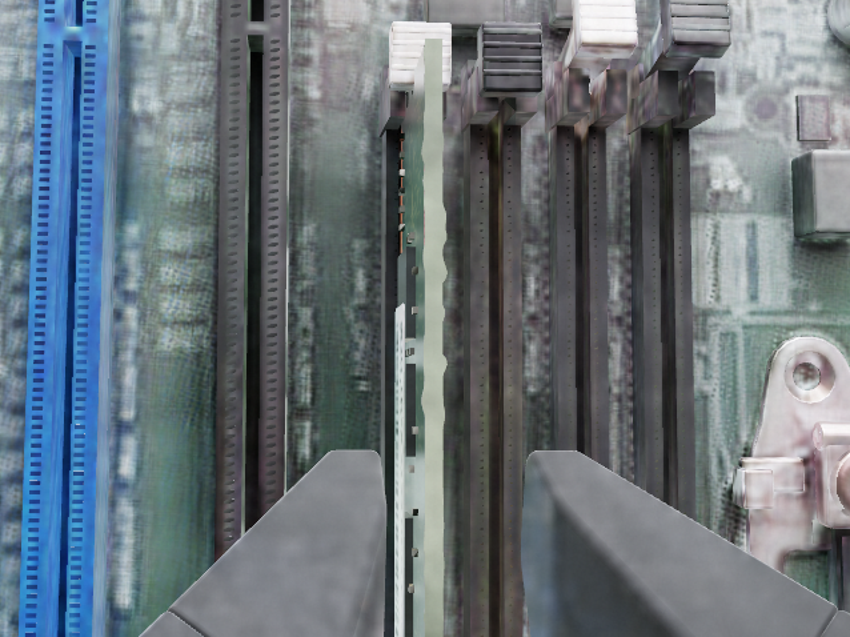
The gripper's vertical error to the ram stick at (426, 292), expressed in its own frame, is 1.2 centimetres up.
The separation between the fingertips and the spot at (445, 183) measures 5.8 centimetres.
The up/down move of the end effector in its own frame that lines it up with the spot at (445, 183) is 1.2 centimetres up.
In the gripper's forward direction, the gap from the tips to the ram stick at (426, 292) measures 2.1 centimetres.
